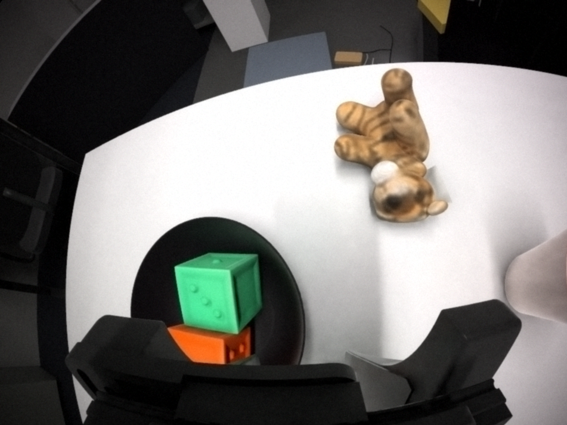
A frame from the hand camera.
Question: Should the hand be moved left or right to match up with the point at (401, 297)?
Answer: For the point at (401, 297), it's right.

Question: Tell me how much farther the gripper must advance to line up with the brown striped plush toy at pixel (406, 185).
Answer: 8 centimeters from the fingertips.

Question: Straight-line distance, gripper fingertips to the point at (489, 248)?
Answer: Approximately 21 centimeters.

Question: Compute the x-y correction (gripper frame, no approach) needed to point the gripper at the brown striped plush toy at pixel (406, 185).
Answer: It's 9 centimeters to the right and 9 centimeters up in the gripper's frame.

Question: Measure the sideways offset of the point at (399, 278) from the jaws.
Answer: It comes to 9 centimeters to the right.

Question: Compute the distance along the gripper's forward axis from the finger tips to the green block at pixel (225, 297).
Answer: Around 5 centimeters forward.

